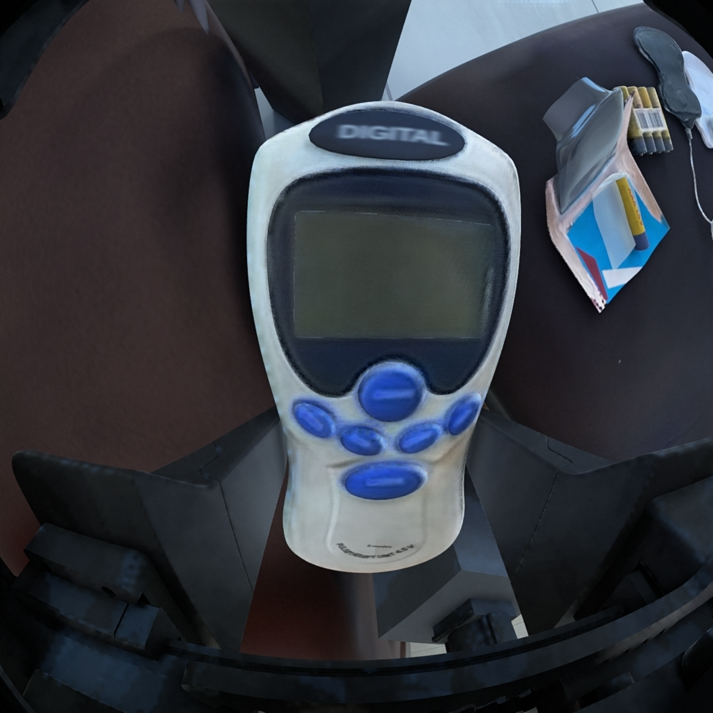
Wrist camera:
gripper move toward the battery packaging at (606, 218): 13.4 cm right / 7.9 cm up / 6.2 cm forward
